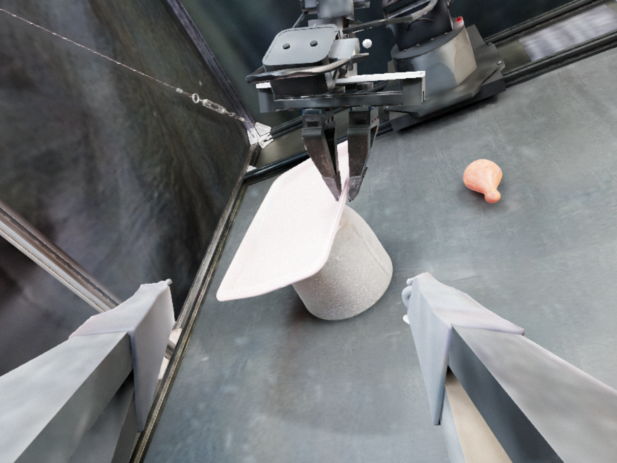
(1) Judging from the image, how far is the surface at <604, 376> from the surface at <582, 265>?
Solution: approx. 11.4 cm
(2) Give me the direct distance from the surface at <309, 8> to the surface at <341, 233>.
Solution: approx. 21.6 cm
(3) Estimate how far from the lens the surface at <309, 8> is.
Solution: approx. 33.1 cm
